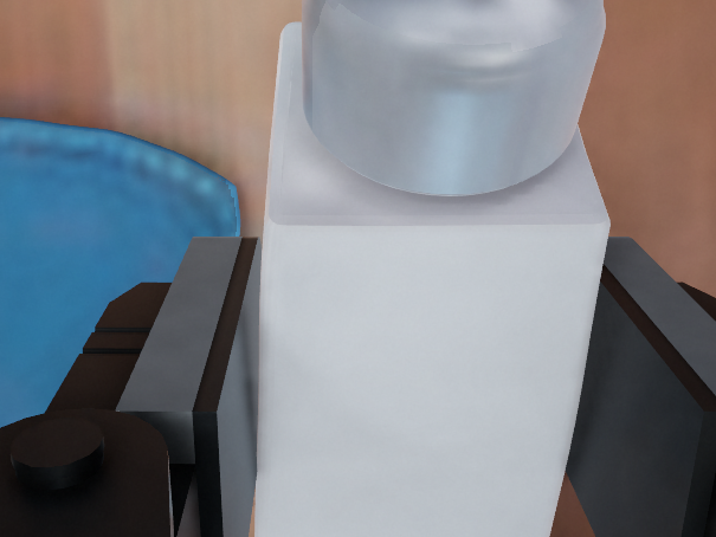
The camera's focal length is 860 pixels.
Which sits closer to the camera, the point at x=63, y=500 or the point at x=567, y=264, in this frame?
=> point at x=63, y=500
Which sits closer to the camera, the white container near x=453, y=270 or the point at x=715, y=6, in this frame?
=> white container near x=453, y=270
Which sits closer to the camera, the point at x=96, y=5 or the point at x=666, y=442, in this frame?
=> point at x=666, y=442
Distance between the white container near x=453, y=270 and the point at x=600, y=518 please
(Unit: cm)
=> 2.8
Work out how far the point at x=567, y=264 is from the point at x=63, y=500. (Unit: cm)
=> 4.1
